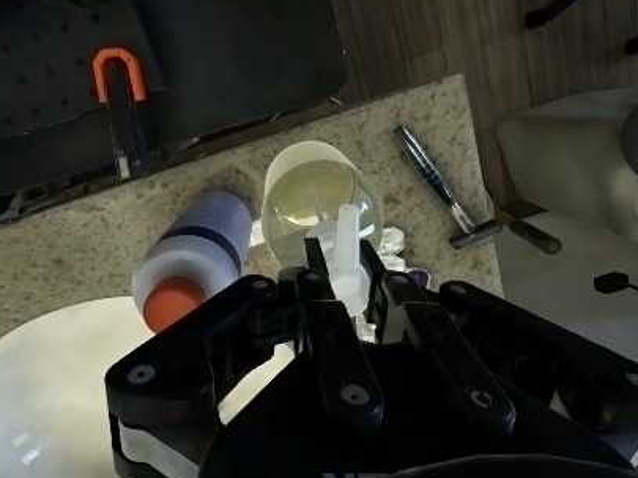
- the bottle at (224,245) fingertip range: 8.9 centimeters
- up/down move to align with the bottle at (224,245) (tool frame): down: 1.8 centimeters
